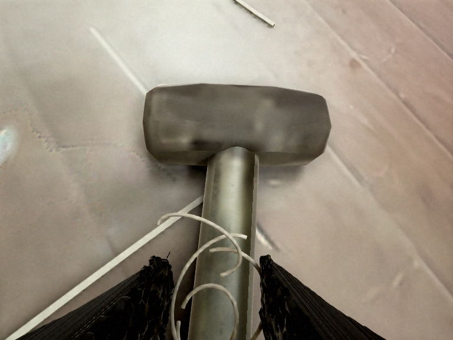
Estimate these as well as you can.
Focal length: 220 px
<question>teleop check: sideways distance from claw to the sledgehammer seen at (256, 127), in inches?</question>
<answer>right 0.7 inches</answer>
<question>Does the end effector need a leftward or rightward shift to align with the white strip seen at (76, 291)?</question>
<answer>left</answer>
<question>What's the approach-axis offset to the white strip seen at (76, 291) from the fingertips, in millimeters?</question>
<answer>29 millimeters</answer>
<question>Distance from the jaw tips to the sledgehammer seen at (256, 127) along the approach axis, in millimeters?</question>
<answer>46 millimeters</answer>
